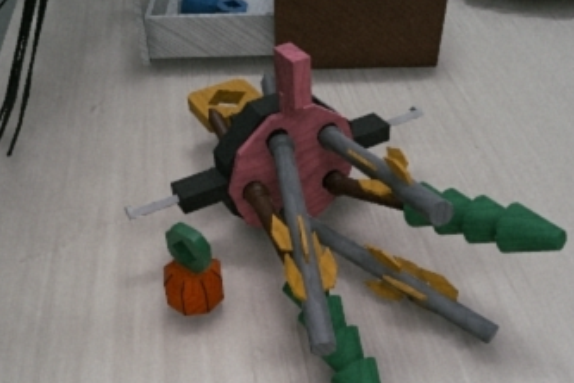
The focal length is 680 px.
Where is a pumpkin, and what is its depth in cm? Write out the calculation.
Location: (190, 292)
Edge pixels: (163, 269), (220, 269)
Span in pixels = 220 - 163 = 57 px
Real span ≈ 3.0 cm
Distance from the camera = focal length × real span / span in pixels = 680 × 3.0 / 57 = 35.8 cm
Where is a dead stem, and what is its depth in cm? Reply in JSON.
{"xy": [305, 251], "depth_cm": 29.5}
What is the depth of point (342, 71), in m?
0.530
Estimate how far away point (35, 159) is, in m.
0.471
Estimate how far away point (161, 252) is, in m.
0.398
